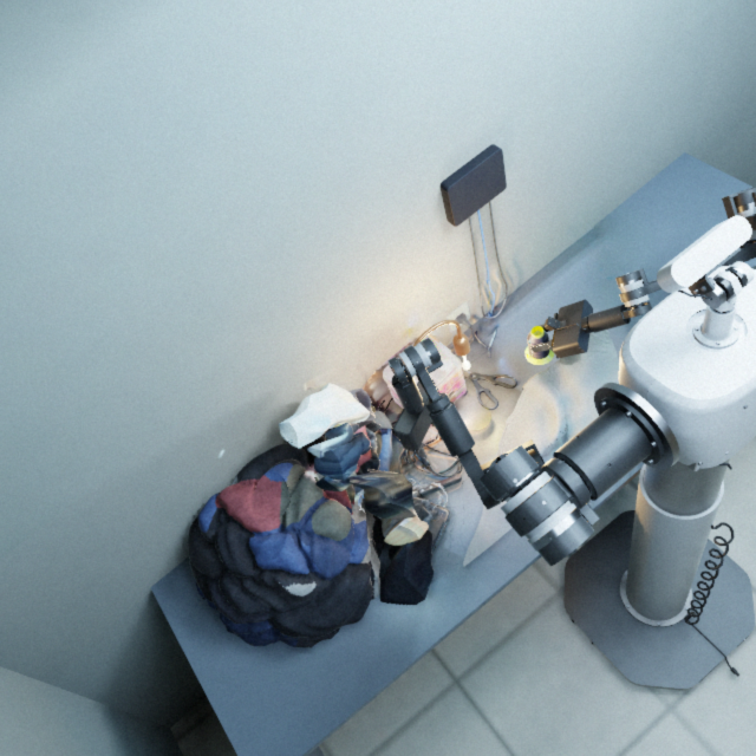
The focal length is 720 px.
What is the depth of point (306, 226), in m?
1.536
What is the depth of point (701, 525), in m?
1.635
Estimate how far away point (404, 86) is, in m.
1.483
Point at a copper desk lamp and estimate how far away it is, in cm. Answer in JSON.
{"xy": [438, 458], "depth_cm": 193.3}
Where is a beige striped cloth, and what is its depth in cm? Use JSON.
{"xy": [399, 528], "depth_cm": 169.9}
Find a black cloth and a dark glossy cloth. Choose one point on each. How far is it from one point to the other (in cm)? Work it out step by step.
Black cloth: at (409, 584), depth ≈ 171.0 cm
Dark glossy cloth: at (395, 493), depth ≈ 168.3 cm
Difference across the image ≈ 22.2 cm
Depth difference = 171.0 - 168.3 = 2.7 cm
Distance = √(difference across the image² + depth difference²) = √(22.2² + 2.7²) = 22.4 cm
